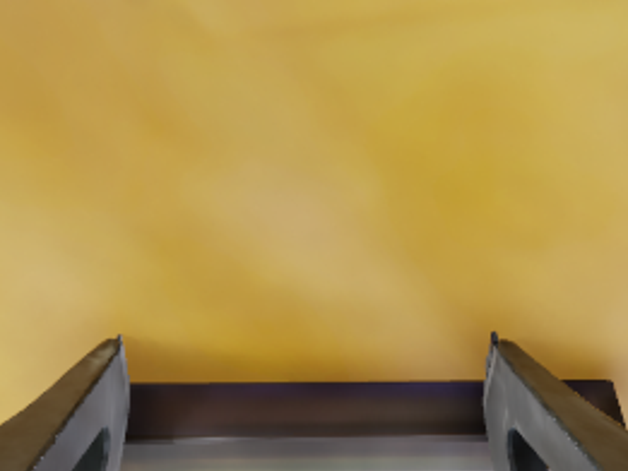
the spot at (326, 469) z-depth (cm): 16.4
the spot at (263, 412) range from camera (cm): 16.1
depth to the spot at (297, 388) (cm): 16.5
the spot at (559, 414) distance from viewpoint (cm): 12.4
